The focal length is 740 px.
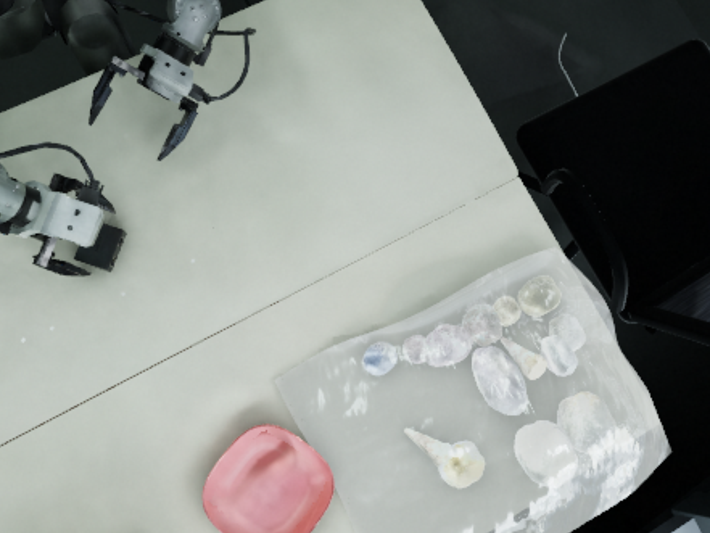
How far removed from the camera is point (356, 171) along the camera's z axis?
1024 millimetres

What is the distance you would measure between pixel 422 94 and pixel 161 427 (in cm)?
57.3

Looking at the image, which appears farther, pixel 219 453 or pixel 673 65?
pixel 673 65

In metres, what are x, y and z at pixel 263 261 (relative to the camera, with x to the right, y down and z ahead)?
(-0.121, -0.006, 0.989)

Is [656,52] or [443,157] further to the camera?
[656,52]

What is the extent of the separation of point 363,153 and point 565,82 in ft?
3.582

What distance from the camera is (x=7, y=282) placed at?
3.149 feet

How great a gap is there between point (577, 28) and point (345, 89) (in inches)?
45.63

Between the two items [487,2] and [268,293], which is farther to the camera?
[487,2]

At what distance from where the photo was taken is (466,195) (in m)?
1.028

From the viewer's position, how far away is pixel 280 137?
1.027 metres

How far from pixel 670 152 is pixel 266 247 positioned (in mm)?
886

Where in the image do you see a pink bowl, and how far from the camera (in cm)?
[258, 503], 92.1 cm

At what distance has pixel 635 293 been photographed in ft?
4.491

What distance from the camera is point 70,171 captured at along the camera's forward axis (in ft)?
3.267

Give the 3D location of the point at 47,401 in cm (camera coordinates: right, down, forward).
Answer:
(-38.0, 16.8, 93.2)

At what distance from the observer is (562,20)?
6.427ft

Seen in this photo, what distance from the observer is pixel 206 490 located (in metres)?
0.896
